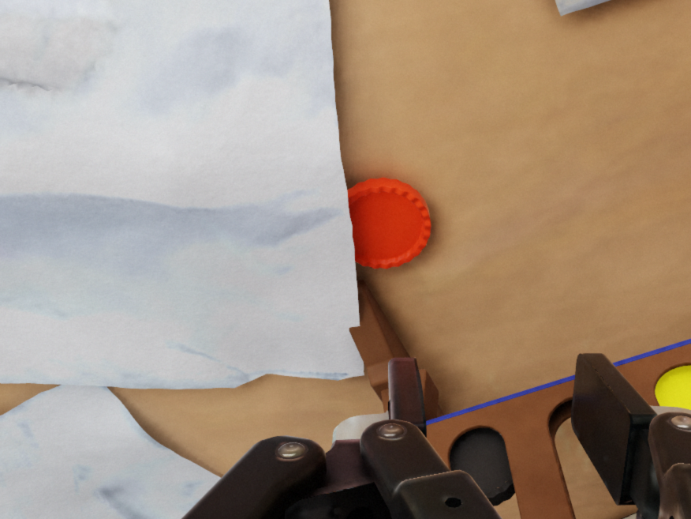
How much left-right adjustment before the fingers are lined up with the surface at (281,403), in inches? Left: 2.9 in
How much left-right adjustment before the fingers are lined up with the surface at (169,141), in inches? Left: 3.4 in
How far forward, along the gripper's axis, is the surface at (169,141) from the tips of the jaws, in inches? Approx. 1.5 in
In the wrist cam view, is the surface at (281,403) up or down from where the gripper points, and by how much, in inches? Down: 2.2 in
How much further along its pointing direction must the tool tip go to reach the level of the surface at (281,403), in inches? Approx. 4.2 in
